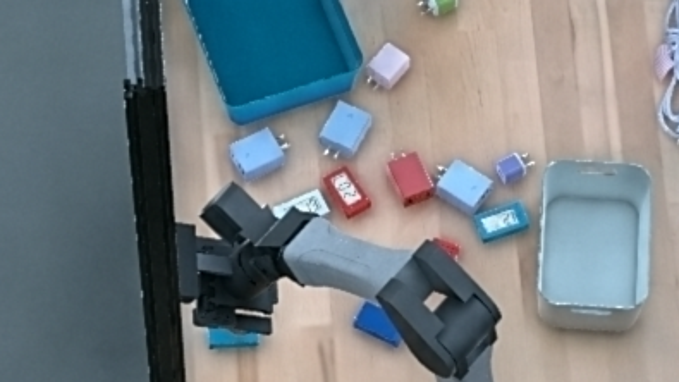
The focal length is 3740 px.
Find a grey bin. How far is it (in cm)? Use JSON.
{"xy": [609, 207], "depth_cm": 461.4}
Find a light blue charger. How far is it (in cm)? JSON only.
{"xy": [265, 150], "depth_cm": 461.5}
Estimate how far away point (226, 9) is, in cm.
472.2
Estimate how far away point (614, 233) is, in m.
4.60
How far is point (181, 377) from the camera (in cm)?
410.0
